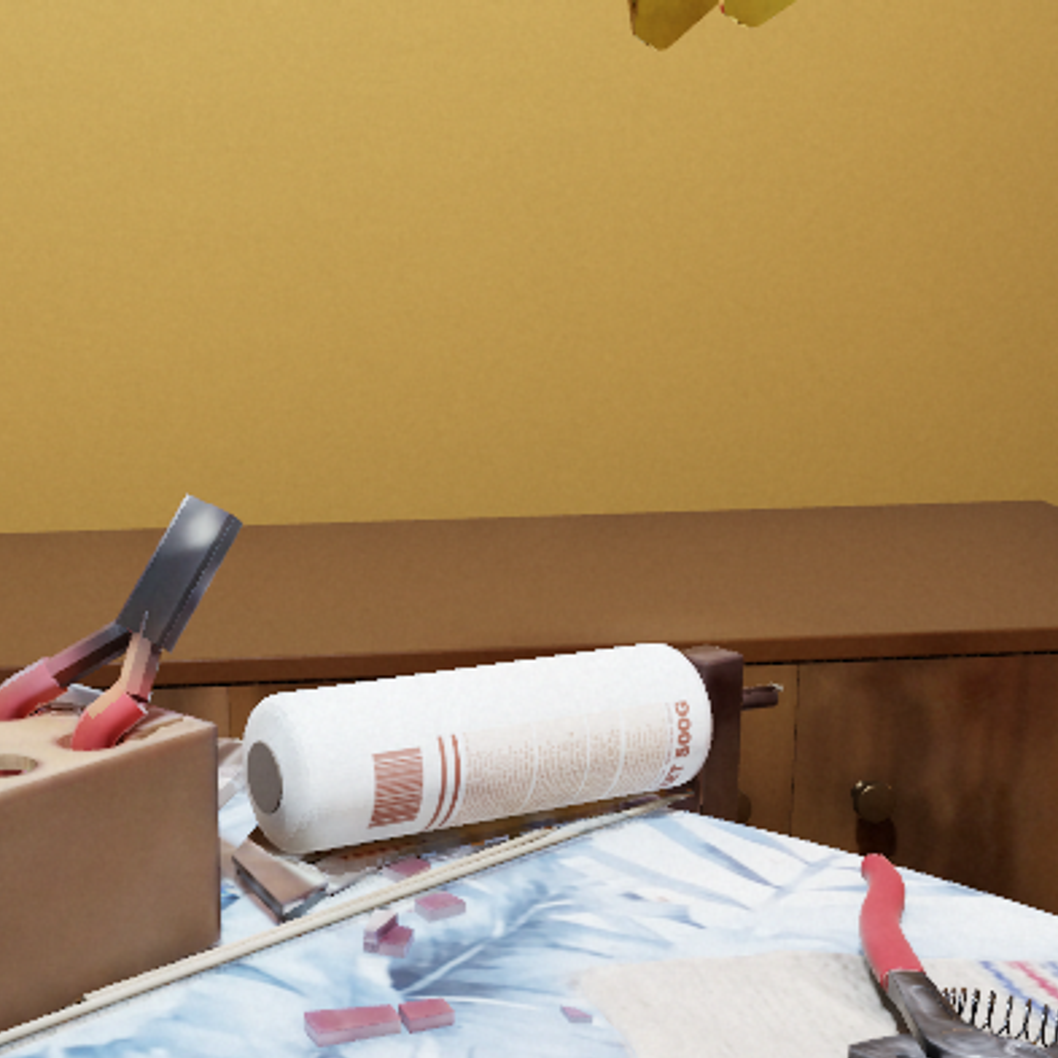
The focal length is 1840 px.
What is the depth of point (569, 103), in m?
1.753
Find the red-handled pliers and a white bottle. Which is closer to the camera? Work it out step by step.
Red-handled pliers: at (179, 593), depth ≈ 60.3 cm
White bottle: at (367, 763), depth ≈ 67.5 cm
Compare the depths: 60.3 < 67.5
Closer to the camera: red-handled pliers
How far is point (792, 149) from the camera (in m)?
1.780
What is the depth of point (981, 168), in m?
1.800
